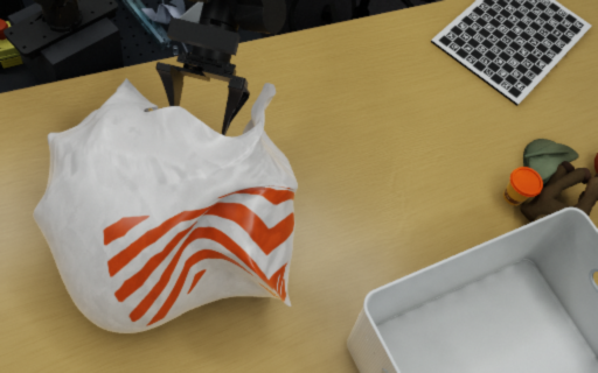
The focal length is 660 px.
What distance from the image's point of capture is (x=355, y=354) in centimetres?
94.7

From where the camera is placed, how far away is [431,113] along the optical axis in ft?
4.018

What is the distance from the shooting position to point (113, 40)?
1224 mm

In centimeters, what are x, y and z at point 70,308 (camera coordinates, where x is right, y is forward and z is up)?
(-32.9, 94.6, -17.6)

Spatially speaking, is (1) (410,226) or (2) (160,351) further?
(1) (410,226)

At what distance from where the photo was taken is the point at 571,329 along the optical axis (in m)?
1.044

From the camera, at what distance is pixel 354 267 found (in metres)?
1.045

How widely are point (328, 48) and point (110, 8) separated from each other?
41.5 cm

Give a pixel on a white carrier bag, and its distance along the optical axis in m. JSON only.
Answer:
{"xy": [103, 215], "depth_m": 0.835}

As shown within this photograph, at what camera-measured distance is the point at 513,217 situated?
1138 mm

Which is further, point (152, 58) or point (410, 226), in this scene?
point (152, 58)

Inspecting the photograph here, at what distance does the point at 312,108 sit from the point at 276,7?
0.309 meters

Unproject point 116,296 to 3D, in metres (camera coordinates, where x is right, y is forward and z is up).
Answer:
(-0.235, 0.845, -0.142)

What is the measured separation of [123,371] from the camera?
914 millimetres

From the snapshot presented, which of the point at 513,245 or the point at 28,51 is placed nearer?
the point at 513,245

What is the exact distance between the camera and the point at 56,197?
85.5cm

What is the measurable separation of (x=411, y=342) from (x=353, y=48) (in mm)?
582

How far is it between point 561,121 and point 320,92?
0.470 meters
